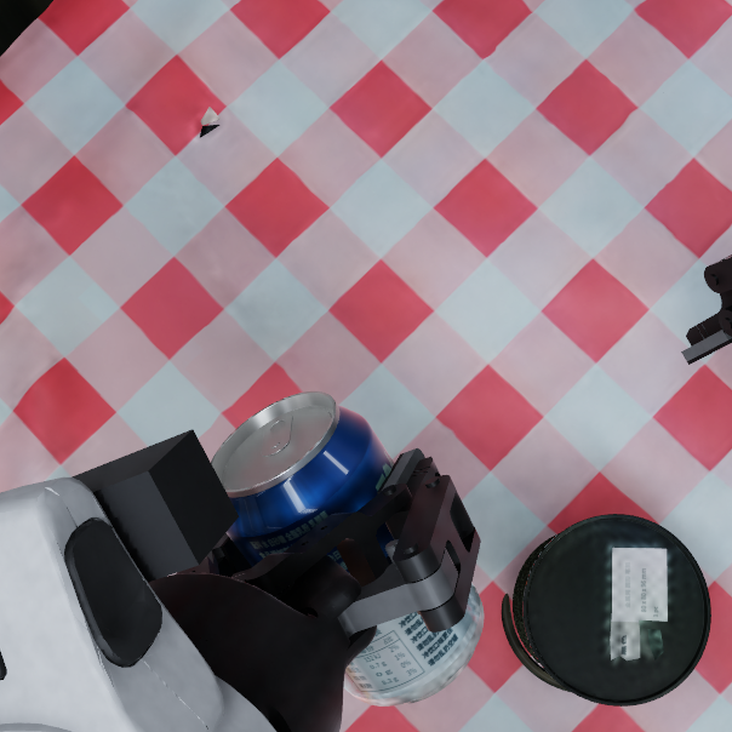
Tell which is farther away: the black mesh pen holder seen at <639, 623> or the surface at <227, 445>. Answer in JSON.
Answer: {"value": "black mesh pen holder seen at <639, 623>"}
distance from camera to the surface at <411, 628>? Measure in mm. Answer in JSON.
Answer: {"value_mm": 417}
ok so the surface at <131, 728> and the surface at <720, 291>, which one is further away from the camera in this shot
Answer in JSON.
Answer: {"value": "surface at <720, 291>"}
